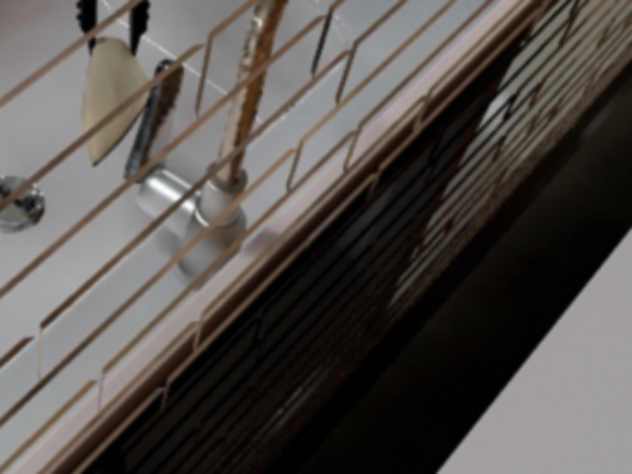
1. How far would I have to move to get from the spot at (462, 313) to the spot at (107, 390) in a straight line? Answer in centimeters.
113 cm
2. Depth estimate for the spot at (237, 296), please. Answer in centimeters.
91 cm
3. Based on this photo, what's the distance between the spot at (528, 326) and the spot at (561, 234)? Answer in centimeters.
19 cm
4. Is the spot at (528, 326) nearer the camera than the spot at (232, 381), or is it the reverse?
the spot at (232, 381)
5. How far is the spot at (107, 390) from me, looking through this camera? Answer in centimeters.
83 cm
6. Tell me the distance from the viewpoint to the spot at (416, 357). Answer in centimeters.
186 cm
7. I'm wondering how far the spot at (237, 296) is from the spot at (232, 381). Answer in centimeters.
66 cm
